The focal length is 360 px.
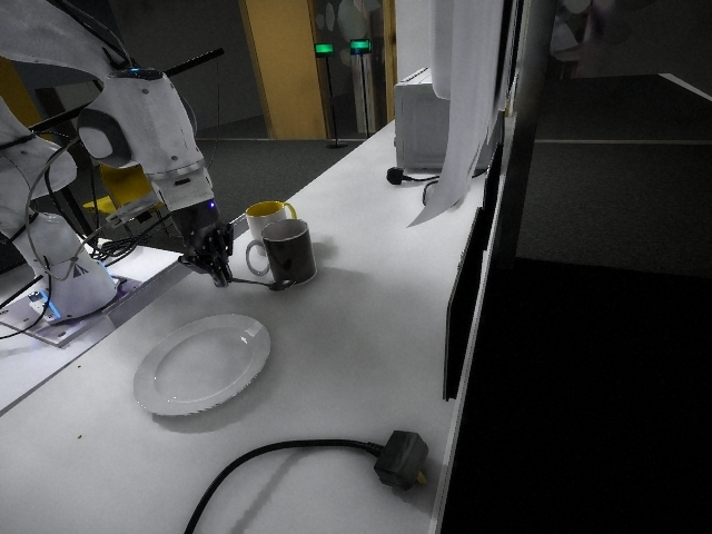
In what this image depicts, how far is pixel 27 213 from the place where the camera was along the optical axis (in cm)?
59.1

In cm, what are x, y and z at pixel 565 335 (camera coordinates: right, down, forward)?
(98.8, 32.2, 170.1)

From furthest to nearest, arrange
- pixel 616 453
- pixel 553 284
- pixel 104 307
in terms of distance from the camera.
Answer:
pixel 553 284 → pixel 616 453 → pixel 104 307

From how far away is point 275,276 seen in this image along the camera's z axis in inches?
26.78

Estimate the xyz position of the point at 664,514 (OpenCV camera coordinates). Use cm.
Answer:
(91.7, 73.5, 107.3)

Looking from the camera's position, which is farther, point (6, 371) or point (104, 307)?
point (104, 307)

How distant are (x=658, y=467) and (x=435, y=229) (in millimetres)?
1157

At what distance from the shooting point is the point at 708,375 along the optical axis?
1448mm

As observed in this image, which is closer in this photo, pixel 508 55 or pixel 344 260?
pixel 508 55

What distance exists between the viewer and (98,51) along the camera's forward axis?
1.908 ft

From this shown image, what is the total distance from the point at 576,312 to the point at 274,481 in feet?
6.162

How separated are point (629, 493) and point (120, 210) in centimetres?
155.7

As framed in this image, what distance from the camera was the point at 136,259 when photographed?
1159 mm

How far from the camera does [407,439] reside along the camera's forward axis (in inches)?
14.34

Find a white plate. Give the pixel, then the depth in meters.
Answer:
(198, 362), 0.533 meters

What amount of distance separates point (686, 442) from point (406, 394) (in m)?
1.400

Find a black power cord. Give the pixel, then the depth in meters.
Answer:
[403, 455], 0.349 meters

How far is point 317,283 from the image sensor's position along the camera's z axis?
2.238 ft

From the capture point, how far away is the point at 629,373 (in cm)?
149.3

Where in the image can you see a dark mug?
(294, 234)
